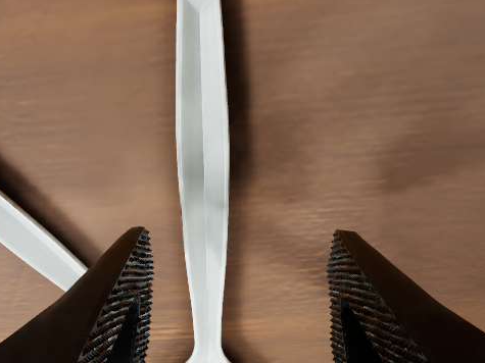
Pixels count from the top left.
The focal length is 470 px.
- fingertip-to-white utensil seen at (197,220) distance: 0.6 in.
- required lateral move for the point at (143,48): Left.
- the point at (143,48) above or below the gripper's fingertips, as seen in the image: Above.
